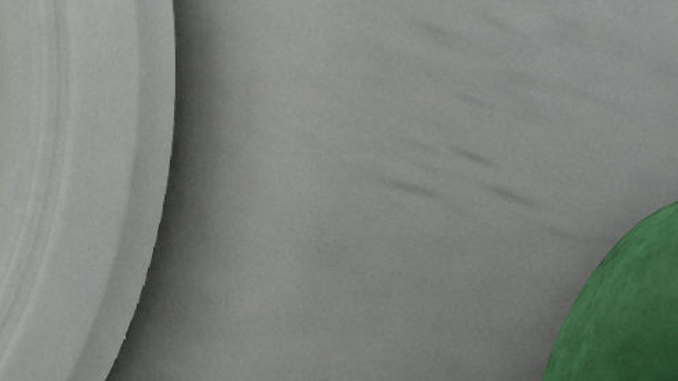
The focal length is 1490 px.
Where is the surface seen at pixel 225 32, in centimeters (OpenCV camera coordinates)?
(-1.4, -2.0, 19.1)

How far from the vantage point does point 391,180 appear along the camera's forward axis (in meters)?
0.192

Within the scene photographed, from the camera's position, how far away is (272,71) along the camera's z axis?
0.628 feet

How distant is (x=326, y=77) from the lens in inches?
7.51

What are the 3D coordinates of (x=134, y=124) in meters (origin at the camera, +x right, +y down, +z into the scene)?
(-0.024, -0.008, 0.175)

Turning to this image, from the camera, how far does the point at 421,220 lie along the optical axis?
19.3cm

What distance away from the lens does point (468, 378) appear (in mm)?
196

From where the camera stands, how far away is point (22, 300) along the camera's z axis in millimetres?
182

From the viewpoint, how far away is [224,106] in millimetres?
193

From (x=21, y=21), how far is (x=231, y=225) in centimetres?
3.7

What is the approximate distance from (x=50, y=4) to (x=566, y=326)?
72mm

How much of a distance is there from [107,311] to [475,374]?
0.050 meters

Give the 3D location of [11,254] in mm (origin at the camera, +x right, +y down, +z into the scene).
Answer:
(-40, 8, 185)

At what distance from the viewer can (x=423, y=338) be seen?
0.196 m

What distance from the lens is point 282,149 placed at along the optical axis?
0.193 m

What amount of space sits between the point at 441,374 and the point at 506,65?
42 millimetres
